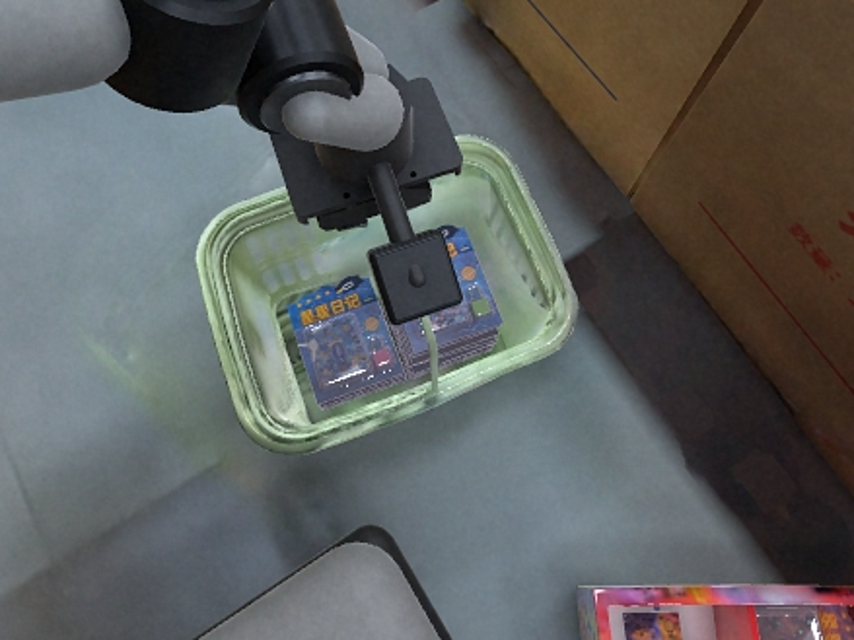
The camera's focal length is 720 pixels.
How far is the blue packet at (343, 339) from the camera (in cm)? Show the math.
True size ≈ 11.9 cm
Endpoints: (324, 288), (361, 388)
Apparent size = √((361 - 324)² + (388 - 288)²) = 107 px
Distance = focal length × true size / apparent size = 720 × 11.9 / 107 = 80.1 cm
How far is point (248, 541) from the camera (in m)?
0.74
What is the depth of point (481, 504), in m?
0.76
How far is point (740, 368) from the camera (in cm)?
81.2
